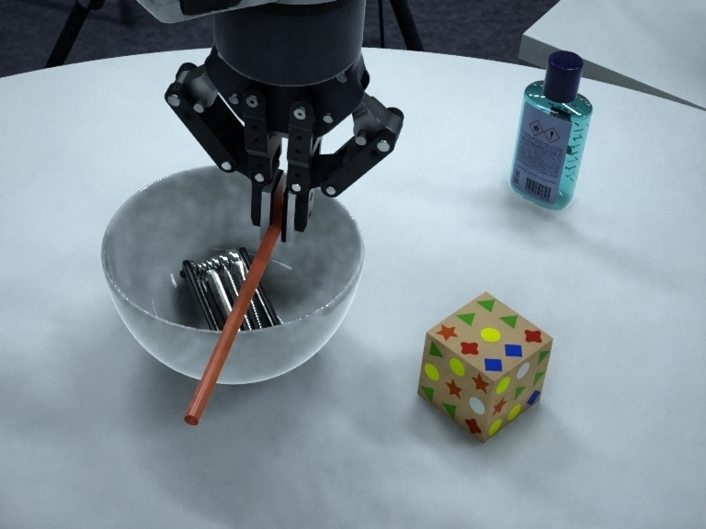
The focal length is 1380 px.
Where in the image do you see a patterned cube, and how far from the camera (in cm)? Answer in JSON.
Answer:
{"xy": [492, 383], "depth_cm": 78.3}

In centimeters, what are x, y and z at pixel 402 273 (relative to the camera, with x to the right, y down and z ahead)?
(3.3, 0.6, 92.2)

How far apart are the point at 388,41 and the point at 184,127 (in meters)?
1.47

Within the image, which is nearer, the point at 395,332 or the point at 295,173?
the point at 295,173

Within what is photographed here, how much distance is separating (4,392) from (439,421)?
260mm

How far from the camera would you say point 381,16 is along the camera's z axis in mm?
1625

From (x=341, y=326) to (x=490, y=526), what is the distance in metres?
0.17

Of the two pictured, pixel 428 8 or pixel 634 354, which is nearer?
pixel 634 354

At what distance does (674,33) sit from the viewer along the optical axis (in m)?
1.17

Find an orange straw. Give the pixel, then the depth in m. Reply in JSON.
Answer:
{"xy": [223, 352], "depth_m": 0.701}

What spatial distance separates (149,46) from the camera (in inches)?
94.34

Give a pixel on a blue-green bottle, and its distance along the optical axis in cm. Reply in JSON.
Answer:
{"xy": [551, 171], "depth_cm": 95.7}

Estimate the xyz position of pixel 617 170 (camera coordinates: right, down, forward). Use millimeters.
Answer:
(194, -69, 1019)

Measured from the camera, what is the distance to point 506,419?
82.2cm

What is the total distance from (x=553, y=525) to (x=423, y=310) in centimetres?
18.1

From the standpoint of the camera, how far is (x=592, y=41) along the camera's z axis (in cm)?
115.0

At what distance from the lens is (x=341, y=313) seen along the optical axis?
79.6 centimetres

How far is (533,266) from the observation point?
93.5 centimetres

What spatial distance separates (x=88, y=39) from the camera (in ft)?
7.88

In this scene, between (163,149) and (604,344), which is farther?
(163,149)
